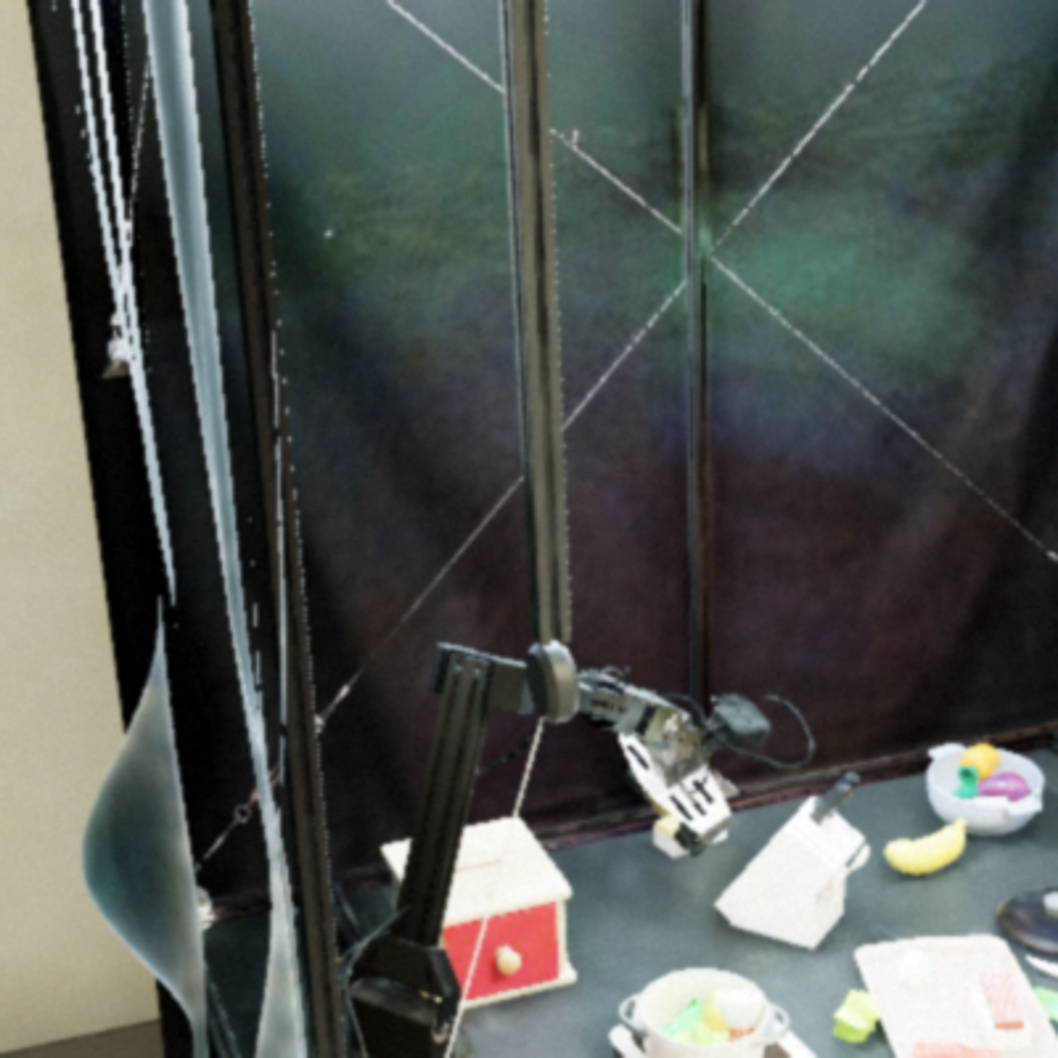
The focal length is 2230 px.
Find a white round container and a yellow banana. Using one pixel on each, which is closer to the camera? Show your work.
White round container: at (699, 985), depth ≈ 206.6 cm
Yellow banana: at (903, 860), depth ≈ 231.9 cm
Compare the depths: 206.6 < 231.9
Closer: white round container
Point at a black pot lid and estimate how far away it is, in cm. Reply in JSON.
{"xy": [1051, 919], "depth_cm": 221.5}
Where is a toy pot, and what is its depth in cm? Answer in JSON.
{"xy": [979, 823], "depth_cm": 236.3}
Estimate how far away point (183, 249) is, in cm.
134.5
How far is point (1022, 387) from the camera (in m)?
2.391
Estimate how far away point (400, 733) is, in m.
2.363
